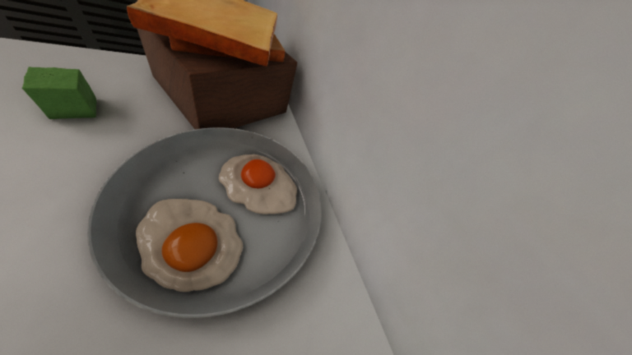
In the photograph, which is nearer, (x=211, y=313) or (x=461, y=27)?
(x=461, y=27)

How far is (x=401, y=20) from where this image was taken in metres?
0.13

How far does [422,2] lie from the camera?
0.12 metres

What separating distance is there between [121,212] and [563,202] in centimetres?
27.0

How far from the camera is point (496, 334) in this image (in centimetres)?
10.2

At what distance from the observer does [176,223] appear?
16.8cm

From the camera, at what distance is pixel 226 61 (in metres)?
0.21

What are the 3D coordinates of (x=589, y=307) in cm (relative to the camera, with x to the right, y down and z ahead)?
(10.2, 4.8, 7.4)

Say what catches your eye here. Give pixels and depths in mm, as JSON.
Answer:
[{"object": "fried egg", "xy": [178, 244], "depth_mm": 151}, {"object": "grey plate", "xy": [264, 236], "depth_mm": 191}, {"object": "green block", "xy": [76, 92], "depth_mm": 189}]

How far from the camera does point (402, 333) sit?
0.16m

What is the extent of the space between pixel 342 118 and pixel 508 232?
151mm

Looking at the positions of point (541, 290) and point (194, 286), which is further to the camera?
point (194, 286)

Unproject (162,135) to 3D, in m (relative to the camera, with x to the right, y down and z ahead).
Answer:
(-0.174, -0.048, 0.227)

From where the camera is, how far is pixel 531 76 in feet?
0.27

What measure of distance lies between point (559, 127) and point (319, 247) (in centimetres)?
18.2

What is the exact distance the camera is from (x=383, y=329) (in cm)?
18.0

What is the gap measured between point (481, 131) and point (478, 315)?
0.10 m

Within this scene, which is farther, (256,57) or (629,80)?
(256,57)
